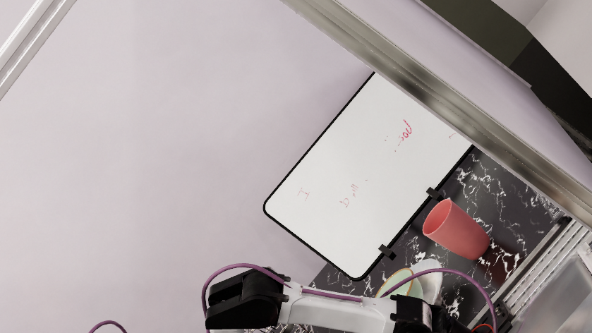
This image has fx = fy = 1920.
<question>How wide does the hand have to open to take the pink cup at <455, 231>, in m?</question>
<answer>0.07 m</answer>
<question>How much distance separates the camera from the pink cup at <455, 231>, in m?</question>
<answer>3.43 m</answer>
<question>Let me check the distance from the pink cup at <455, 231> to the whiteboard at <402, 155>. Measure in m.</question>
<answer>0.42 m</answer>
